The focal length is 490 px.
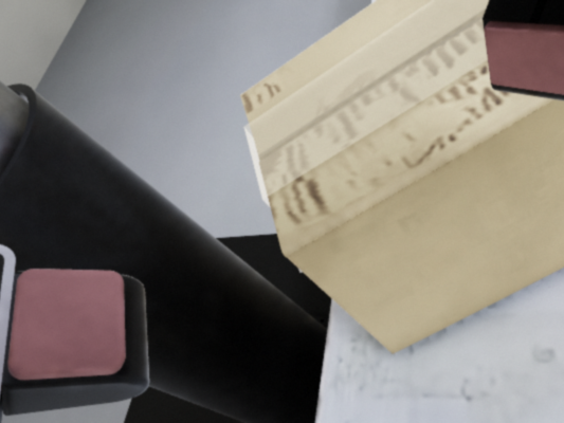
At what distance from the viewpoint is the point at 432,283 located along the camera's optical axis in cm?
24.5

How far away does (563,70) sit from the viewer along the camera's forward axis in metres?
0.119

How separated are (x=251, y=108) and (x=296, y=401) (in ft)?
1.496

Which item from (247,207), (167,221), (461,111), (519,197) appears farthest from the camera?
(247,207)

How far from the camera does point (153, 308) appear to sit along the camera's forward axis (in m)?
0.411

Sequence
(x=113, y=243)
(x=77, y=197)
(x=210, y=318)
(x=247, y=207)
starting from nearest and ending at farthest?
(x=77, y=197)
(x=113, y=243)
(x=210, y=318)
(x=247, y=207)

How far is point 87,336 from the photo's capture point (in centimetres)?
9.6

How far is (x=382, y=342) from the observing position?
277mm

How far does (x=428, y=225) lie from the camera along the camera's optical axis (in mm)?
208

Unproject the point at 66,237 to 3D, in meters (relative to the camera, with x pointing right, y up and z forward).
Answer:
(-0.149, -0.018, 0.341)

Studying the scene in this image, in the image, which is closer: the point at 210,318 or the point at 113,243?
the point at 113,243

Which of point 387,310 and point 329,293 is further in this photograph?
point 387,310

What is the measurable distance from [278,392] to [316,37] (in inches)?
62.95

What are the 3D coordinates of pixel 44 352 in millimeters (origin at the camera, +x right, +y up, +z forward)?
(-44, -26, 91)

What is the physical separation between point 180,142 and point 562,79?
1.945m

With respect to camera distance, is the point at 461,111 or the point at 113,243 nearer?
the point at 461,111

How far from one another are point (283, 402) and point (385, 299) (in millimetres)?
399

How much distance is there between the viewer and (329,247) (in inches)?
7.88

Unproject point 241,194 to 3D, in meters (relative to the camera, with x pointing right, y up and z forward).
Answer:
(-0.134, 0.058, 1.650)

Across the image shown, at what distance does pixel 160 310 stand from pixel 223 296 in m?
0.076

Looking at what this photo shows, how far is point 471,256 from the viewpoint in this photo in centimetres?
23.6

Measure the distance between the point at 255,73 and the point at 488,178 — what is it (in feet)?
6.152

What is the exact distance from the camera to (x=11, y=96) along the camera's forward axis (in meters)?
0.339
